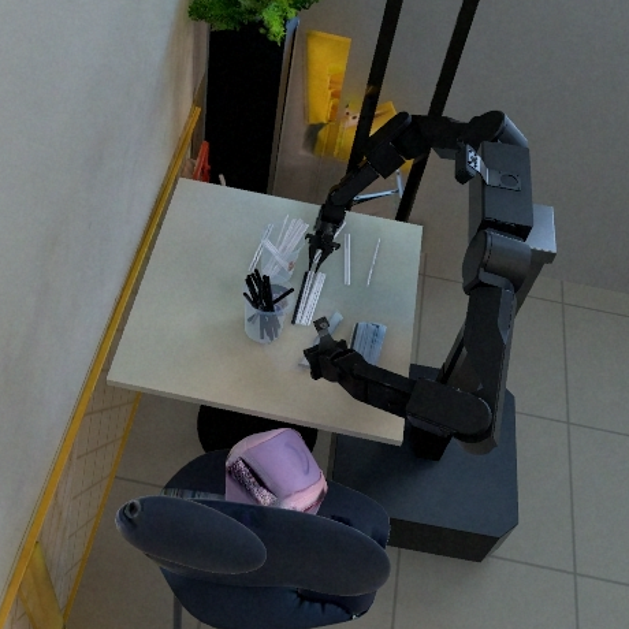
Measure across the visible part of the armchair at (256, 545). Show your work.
True span ≈ 59.5 cm
Edge pixels: (127, 542), (385, 548)
Span in the image = √((385 − 127)² + (548 − 542)²) = 258 px
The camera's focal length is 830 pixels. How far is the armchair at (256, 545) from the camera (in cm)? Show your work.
Depth = focal length × true span / span in the image = 830 × 59.5 / 258 = 191.4 cm
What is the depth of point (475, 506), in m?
2.66
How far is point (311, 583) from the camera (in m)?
2.07
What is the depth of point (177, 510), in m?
1.70
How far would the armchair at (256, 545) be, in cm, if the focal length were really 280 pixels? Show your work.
Depth = focal length × true span / span in the image = 280 × 59.5 / 258 = 64.6 cm
